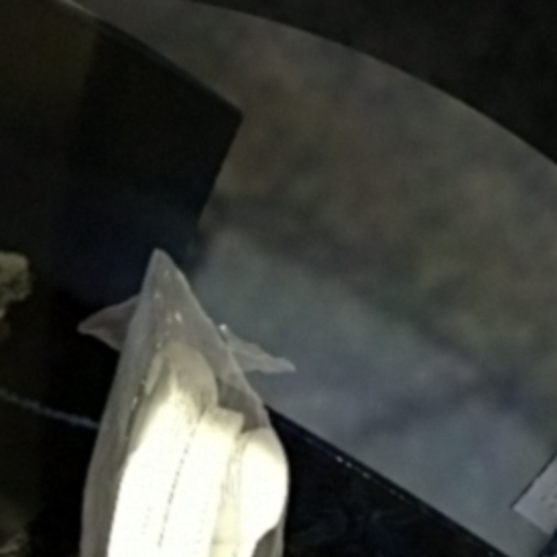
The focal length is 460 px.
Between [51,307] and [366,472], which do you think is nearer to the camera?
[51,307]

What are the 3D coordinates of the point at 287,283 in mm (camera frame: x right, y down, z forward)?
(8, 5, 425)

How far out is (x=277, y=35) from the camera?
1.301 ft

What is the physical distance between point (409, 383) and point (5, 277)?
0.36m

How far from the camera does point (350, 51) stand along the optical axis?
0.39 m

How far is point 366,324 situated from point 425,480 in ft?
0.56

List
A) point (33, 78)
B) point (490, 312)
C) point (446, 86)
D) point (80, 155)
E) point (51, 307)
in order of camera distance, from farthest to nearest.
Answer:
1. point (490, 312)
2. point (446, 86)
3. point (51, 307)
4. point (80, 155)
5. point (33, 78)

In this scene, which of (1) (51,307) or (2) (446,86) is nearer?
(1) (51,307)

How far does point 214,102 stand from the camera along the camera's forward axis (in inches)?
10.48

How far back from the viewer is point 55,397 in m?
0.24

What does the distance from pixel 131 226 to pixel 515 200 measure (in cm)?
32.3

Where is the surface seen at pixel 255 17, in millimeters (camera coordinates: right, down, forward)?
(-8, -254, 397)

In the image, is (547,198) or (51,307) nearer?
(51,307)

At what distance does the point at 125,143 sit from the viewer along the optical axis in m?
0.20

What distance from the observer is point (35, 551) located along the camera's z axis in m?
0.26

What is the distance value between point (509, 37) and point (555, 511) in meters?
0.43

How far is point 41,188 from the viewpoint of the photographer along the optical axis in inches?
6.13

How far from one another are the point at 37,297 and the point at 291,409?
30.8cm

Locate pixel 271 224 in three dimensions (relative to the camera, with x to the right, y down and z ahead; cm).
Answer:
(-0.5, -5.0, 42.1)

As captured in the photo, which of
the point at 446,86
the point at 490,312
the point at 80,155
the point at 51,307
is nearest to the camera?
the point at 80,155

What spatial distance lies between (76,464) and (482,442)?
0.38m

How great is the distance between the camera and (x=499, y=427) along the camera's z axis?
39.8cm

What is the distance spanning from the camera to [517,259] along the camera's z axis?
1.250 feet
